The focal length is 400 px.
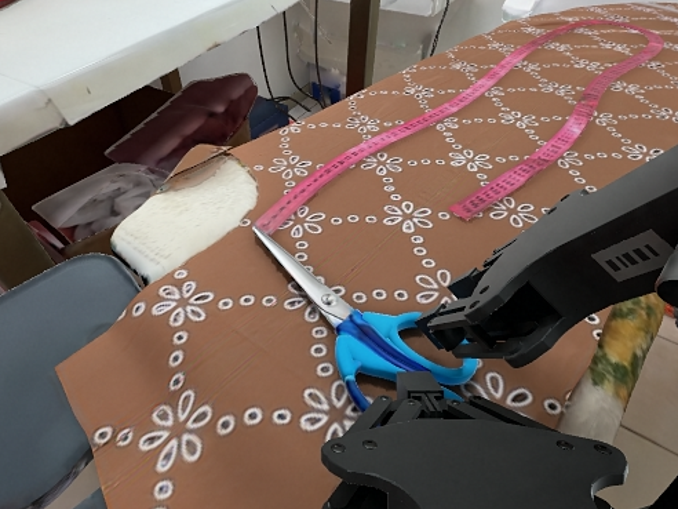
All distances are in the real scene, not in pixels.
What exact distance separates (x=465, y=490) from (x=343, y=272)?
6.41 inches

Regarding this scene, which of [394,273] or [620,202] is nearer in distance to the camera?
[620,202]

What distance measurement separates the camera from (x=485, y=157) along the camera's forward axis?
376 millimetres

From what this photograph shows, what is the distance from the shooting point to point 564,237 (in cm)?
14.1

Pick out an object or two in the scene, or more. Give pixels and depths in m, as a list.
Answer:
- blue handled scissors (367, 351): 0.218 m
- ironing board cover (177, 215): 0.287 m

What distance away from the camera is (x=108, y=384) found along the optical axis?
218 mm

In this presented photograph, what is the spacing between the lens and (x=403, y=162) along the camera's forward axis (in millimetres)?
363

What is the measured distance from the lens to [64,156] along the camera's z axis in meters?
0.81

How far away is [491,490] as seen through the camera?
0.12m

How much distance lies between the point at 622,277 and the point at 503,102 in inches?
15.17

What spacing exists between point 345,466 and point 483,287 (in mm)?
83

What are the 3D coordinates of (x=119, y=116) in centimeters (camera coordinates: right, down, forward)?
(-53.7, -33.7, 89.5)

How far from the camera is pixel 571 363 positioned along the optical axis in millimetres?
238

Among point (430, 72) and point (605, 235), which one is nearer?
point (605, 235)

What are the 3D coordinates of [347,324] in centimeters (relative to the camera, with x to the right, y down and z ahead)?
(0.3, 3.8, 22.9)

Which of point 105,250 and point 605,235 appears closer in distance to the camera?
point 605,235

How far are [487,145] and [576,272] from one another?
28.3 centimetres

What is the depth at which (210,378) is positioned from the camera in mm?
211
